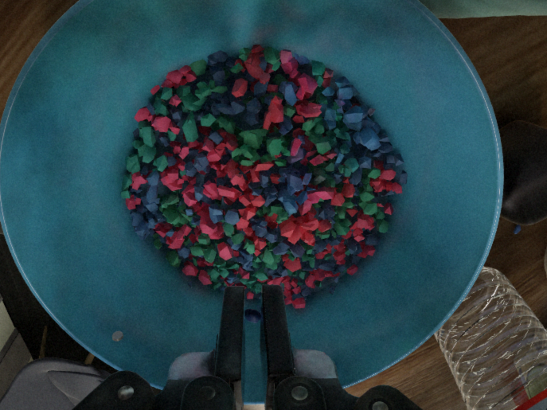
How far is it from the blue bowl at (445, 131) over to the spot at (400, 4)? Tell me briefly.
Answer: About 4.9 centimetres apart.
How much distance separates the camera from the blue bowl at (445, 131)? Tell me briefly.
Answer: Somewhere near 10.6 centimetres.
In three-dimensional space, how far apart are the spot at (416, 181) and the spot at (388, 69)? Tell me briefly.
Answer: Just about 4.9 centimetres.
How far are the spot at (50, 206) and the spot at (6, 400) from each other? Answer in a sentence.
Answer: I'd say 185.5 centimetres.
